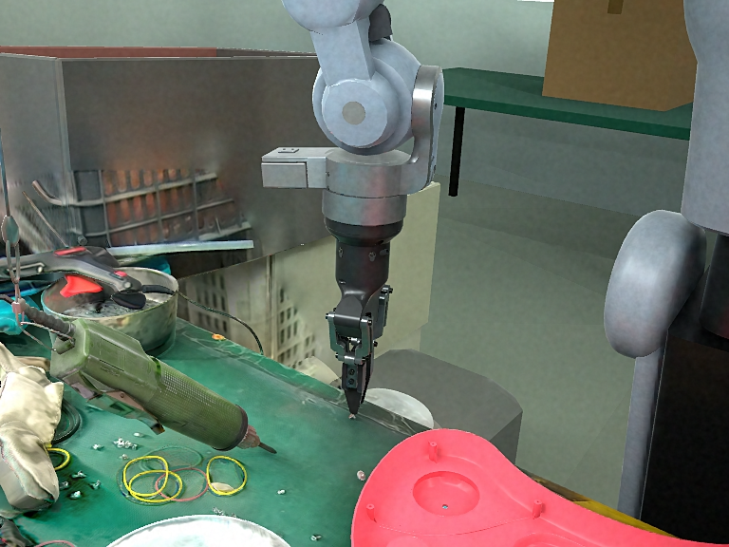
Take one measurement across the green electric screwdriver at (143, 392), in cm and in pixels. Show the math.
True span ≈ 4.6 cm
Edge pixels: (131, 418), (159, 360)
Apparent span = √((159 - 131)² + (418 - 360)²) = 64 px
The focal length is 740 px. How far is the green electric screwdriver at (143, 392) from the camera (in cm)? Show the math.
Depth = focal length · true span / apparent span = 740 · 4.6 / 64 = 53.2 cm
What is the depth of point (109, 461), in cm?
65.8
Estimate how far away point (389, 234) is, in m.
0.636
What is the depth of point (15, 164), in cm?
93.3
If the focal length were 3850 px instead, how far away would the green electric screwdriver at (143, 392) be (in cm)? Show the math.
Depth = focal length · true span / apparent span = 3850 · 4.6 / 64 = 276.7 cm
